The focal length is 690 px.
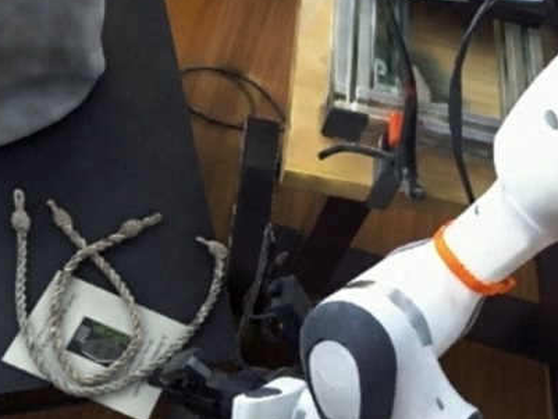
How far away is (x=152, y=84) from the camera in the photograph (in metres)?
1.033

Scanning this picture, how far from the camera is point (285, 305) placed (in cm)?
63.1

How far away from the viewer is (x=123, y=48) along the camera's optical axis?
3.475 feet

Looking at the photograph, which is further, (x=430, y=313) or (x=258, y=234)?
(x=258, y=234)

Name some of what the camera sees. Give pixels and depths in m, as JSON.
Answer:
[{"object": "white rope", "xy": [43, 369], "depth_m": 0.756}, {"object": "white card", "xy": [92, 313], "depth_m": 0.815}]

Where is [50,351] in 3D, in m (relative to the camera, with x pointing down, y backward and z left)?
(0.163, -0.780, 0.262)

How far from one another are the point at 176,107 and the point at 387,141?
1.472ft

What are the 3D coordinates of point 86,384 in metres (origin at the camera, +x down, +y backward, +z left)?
(0.199, -0.767, 0.217)

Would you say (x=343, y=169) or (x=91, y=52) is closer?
(x=343, y=169)

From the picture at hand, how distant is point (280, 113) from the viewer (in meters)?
1.661

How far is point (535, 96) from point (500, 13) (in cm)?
41.2

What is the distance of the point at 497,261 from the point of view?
0.547m

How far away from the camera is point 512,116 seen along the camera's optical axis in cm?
41.4

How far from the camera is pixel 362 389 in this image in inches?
19.71

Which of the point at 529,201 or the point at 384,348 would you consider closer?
the point at 529,201

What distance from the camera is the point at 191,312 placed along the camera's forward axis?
2.775 ft

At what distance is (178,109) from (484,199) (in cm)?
58.3

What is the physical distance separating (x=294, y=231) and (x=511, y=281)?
837 millimetres
